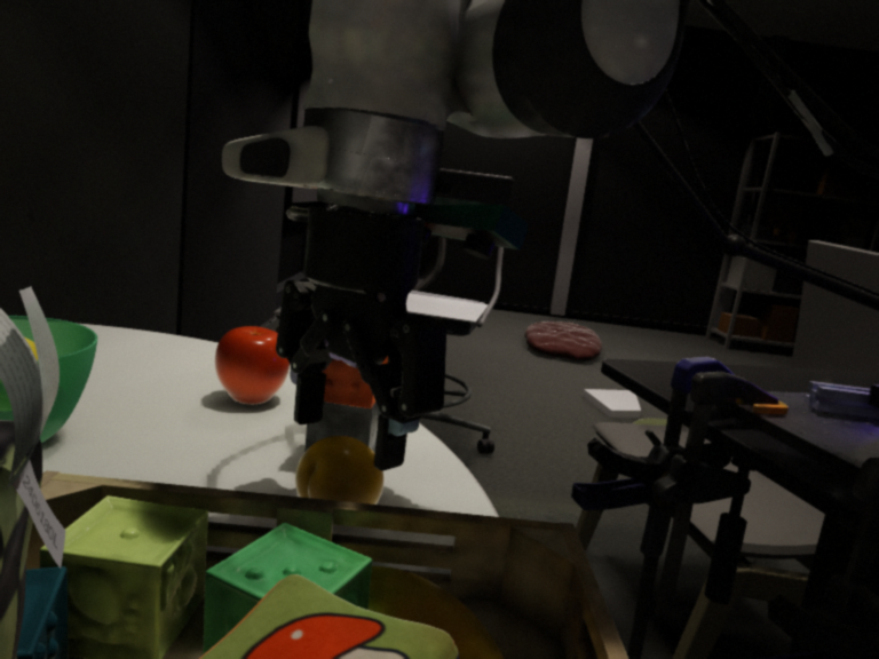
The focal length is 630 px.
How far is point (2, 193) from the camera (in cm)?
145.4
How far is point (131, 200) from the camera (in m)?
2.089
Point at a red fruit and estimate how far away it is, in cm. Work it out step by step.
Pixel: (255, 352)
Edge pixels: (252, 326), (252, 403)
Size in the image = 403 - 326 = 77 px
Physical size ≈ 8.0 cm
Distance = focal length * physical size / size in the image = 630 * 8.0 / 77 = 65.5 cm
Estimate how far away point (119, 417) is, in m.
0.568
